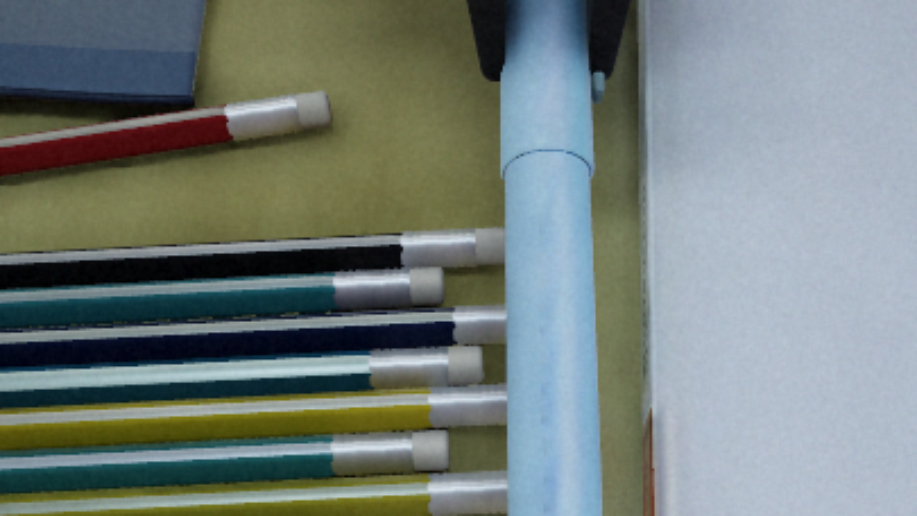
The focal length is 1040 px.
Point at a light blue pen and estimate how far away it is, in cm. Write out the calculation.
Location: (558, 383)
Opposite edges: (507, 454), (599, 453)
Size in pixels = √((599 − 507)² + (454 − 453)²) = 92 px
Actual size ≈ 1.2 cm
Distance from the camera = focal length × actual size ÷ size in pixels = 1040 × 1.2 ÷ 92 = 13.6 cm
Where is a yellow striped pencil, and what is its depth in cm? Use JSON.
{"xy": [388, 505], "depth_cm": 16.8}
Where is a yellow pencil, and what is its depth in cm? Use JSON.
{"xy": [195, 413], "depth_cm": 17.2}
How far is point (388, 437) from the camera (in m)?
0.17
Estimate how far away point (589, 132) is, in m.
0.15
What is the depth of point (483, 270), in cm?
19.1
